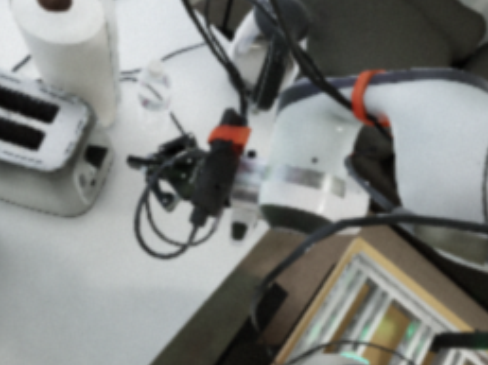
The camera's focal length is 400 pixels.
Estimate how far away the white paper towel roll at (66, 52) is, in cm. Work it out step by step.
True size ≈ 12.3 cm
Edge pixels: (36, 66), (107, 34)
Apparent size = √((107 - 36)² + (66 - 34)²) = 78 px
Depth = focal length × true size / apparent size = 400 × 12.3 / 78 = 63.1 cm
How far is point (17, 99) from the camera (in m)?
0.644
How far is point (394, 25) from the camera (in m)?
1.535
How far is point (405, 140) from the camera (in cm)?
28.0
